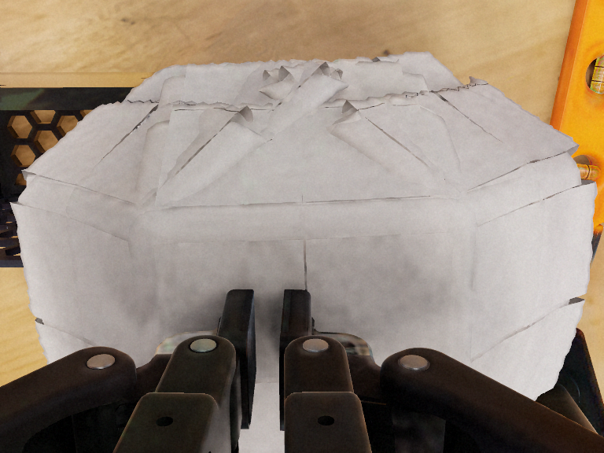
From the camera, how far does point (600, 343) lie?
438 millimetres

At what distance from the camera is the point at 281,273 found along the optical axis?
0.15 metres

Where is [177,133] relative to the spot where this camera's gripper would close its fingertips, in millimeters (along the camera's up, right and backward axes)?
(47, -25, -2)

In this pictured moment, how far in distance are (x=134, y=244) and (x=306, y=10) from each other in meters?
0.27

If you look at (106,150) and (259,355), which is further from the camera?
(106,150)

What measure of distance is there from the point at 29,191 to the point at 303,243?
0.09 metres

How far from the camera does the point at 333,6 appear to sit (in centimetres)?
38.0

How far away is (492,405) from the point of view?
104 mm

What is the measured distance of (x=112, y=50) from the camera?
1.276ft

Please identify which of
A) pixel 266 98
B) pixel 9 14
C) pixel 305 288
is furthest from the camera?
pixel 9 14

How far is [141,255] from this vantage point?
153mm

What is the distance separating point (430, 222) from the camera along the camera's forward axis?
15.2 cm

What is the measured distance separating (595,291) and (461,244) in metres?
0.32

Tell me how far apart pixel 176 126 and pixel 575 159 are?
1.012 ft

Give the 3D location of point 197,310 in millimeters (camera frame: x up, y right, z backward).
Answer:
(-20, -25, -156)

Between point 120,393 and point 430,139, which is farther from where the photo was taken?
point 430,139

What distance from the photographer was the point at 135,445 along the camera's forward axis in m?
0.09

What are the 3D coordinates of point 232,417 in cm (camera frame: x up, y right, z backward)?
(-3.7, -1.3, -12.5)

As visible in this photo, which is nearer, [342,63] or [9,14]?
[342,63]

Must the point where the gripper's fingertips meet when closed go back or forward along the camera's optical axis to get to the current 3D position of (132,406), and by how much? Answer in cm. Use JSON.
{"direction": "back", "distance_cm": 5.4}

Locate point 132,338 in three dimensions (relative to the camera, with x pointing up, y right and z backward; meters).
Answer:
(-0.029, -0.043, -0.165)

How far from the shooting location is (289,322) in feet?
0.45

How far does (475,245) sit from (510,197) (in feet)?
0.07

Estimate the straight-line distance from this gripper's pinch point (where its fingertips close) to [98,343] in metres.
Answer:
0.05

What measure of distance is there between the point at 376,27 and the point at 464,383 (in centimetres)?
30.9

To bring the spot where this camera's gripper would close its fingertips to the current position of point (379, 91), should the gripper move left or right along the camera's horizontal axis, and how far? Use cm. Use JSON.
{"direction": "right", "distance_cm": 3.1}

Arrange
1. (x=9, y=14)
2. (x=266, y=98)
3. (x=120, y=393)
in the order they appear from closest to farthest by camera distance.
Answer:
(x=120, y=393)
(x=266, y=98)
(x=9, y=14)
